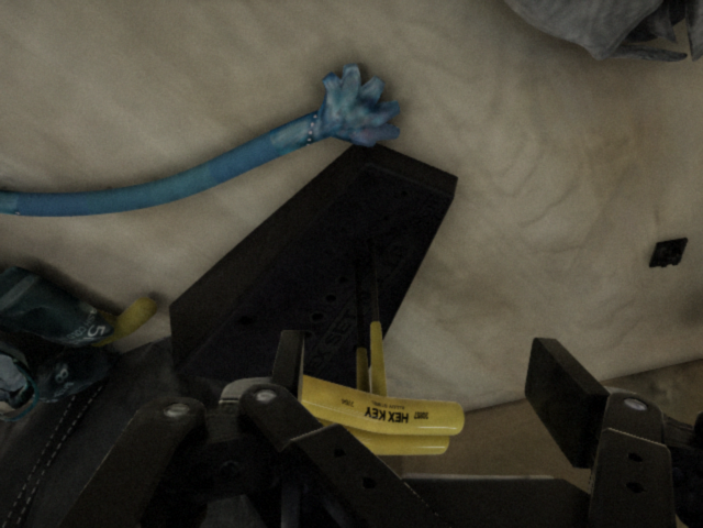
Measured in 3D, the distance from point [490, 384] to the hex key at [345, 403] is 31 centimetres.
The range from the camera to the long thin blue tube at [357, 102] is 20 centimetres.
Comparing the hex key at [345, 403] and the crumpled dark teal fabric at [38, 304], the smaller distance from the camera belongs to the hex key.
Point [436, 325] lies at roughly 38 centimetres from the camera.
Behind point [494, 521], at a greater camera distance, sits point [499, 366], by 35 centimetres.
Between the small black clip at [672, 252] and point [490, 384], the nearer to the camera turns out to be the small black clip at [672, 252].
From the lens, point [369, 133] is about 21 centimetres away.
